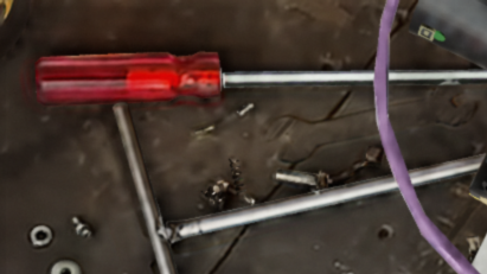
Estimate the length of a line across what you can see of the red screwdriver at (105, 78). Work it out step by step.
Real size ≈ 9.2 cm
Edge pixels: (35, 82), (221, 74)
Apparent size = sqrt((221 - 35)^2 + (82 - 74)^2) = 186 px
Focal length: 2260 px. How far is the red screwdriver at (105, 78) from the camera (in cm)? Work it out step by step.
Distance = focal length * real size / apparent size = 2260 * 9.2 / 186 = 111.8 cm
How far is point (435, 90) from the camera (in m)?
1.16
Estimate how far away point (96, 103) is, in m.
1.14
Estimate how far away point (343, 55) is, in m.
1.17
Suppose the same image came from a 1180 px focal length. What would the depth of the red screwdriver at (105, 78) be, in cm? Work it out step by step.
Distance = focal length * real size / apparent size = 1180 * 9.2 / 186 = 58.4 cm
